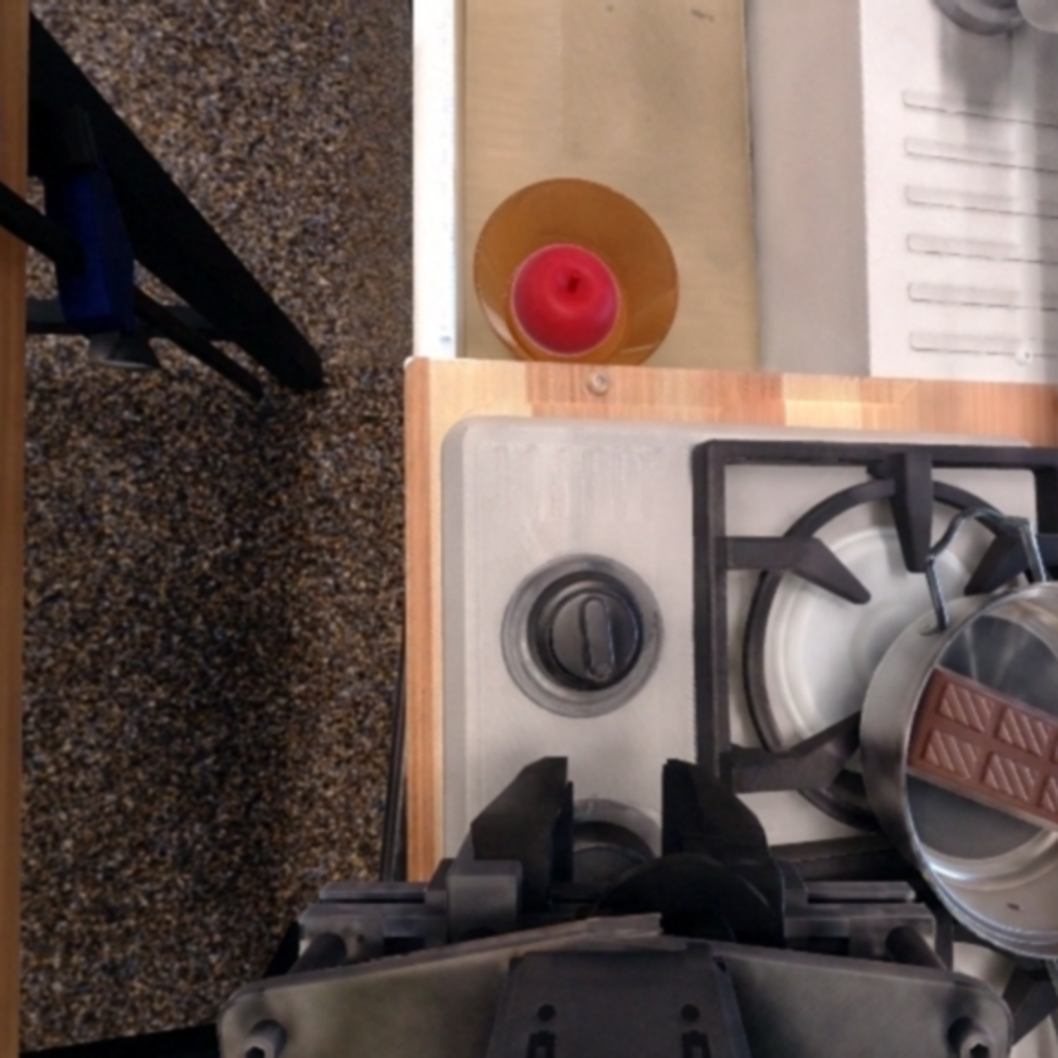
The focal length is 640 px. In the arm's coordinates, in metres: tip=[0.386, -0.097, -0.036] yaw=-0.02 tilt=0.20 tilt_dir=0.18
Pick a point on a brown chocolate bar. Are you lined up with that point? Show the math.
Brown chocolate bar: pixel (1012, 752)
Spot straight below the gripper: (584, 747)
Error right in the image: about 0.120 m
Error up in the image: about 0.001 m
Image right, in the arm's axes = (cos(yaw), sin(yaw)) = (cos(-0.02), sin(-0.02)) = (1.000, -0.020)
Image up, in the arm's axes = (-sin(yaw), cos(yaw)) = (0.020, 1.000)
Move = error right * image right + error up * image up = 0.120 * (1.000, -0.020) + 0.001 * (0.020, 1.000) = (0.120, -0.001) m
Goal = tip + move = (0.386, -0.097) + (0.120, -0.001) = (0.506, -0.098) m
Distance to move = sqrt(0.120^2 + (-0.001)^2) = 0.120 m
Lined up (within 0.02 m)? 0.120 >= 0.02, so no
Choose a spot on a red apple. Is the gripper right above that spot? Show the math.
Red apple: pixel (548, 294)
Spot straight below the gripper: (584, 747)
Error right in the image: about -0.006 m
Error up in the image: about 0.162 m
Image right, in the arm's axes = (cos(yaw), sin(yaw)) = (cos(-0.02), sin(-0.02)) = (1.000, -0.020)
Image up, in the arm's axes = (-sin(yaw), cos(yaw)) = (0.020, 1.000)
Move = error right * image right + error up * image up = -0.006 * (1.000, -0.020) + 0.162 * (0.020, 1.000) = (-0.003, 0.162) m
Goal = tip + move = (0.386, -0.097) + (-0.003, 0.162) = (0.383, 0.065) m
Distance to move = sqrt((-0.003)^2 + 0.162^2) = 0.162 m
Lined up (within 0.02 m)? 0.162 >= 0.02, so no
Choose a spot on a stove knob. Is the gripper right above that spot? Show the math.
Stove knob: pixel (581, 618)
Spot straight below the gripper: (584, 747)
Error right in the image: about -0.004 m
Error up in the image: about 0.041 m
Image right, in the arm's axes = (cos(yaw), sin(yaw)) = (cos(-0.02), sin(-0.02)) = (1.000, -0.020)
Image up, in the arm's axes = (-sin(yaw), cos(yaw)) = (0.020, 1.000)
Move = error right * image right + error up * image up = -0.004 * (1.000, -0.020) + 0.041 * (0.020, 1.000) = (-0.003, 0.041) m
Goal = tip + move = (0.386, -0.097) + (-0.003, 0.041) = (0.383, -0.056) m
Distance to move = sqrt((-0.003)^2 + 0.041^2) = 0.041 m
Lined up (within 0.02 m)? 0.041 >= 0.02, so no
